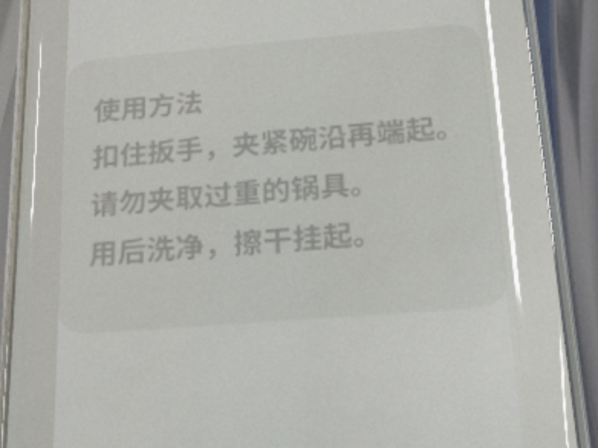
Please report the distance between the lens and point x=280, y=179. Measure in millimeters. about 149 mm
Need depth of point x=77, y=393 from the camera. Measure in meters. about 0.143 m
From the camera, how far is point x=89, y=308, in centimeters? about 14.6 cm
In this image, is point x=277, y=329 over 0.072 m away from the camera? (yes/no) yes
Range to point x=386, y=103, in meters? about 0.151 m
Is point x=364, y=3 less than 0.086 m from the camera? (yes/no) no
